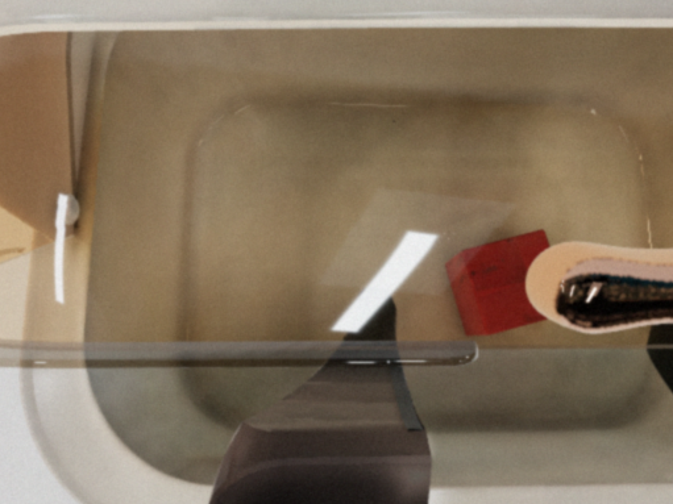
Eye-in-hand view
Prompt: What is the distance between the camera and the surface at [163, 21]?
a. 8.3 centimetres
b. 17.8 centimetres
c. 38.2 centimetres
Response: a

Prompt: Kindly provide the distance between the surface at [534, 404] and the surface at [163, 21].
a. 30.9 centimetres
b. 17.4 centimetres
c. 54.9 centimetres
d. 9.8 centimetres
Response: a

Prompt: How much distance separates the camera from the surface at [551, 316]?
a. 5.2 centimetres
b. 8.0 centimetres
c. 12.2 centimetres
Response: b

